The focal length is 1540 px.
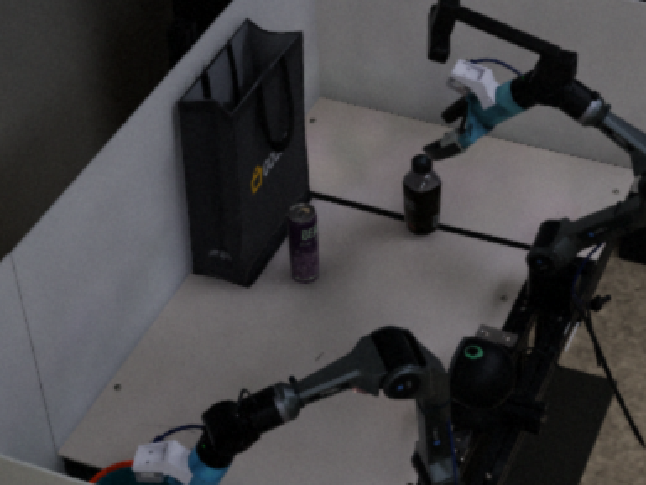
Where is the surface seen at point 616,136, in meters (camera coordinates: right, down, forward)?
(0.487, -0.175, 2.542)

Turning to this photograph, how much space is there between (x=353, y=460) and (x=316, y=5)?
1063 millimetres

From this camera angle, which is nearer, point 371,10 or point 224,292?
point 224,292

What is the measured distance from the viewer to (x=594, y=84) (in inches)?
119.35

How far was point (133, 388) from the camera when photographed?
2718 millimetres

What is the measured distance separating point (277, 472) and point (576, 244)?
0.665 metres

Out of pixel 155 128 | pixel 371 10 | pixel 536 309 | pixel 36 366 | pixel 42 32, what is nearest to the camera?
pixel 36 366

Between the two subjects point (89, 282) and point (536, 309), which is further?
point (536, 309)

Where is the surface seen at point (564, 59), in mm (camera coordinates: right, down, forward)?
(346, -262, 2194)

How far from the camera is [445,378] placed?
222.5 cm

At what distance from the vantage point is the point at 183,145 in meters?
2.733

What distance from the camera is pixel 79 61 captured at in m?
4.073

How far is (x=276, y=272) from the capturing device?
115.32 inches

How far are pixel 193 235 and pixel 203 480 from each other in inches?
29.20

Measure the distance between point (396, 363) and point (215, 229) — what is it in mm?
790

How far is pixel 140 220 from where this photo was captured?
268.8 cm

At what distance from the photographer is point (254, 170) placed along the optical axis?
2793mm
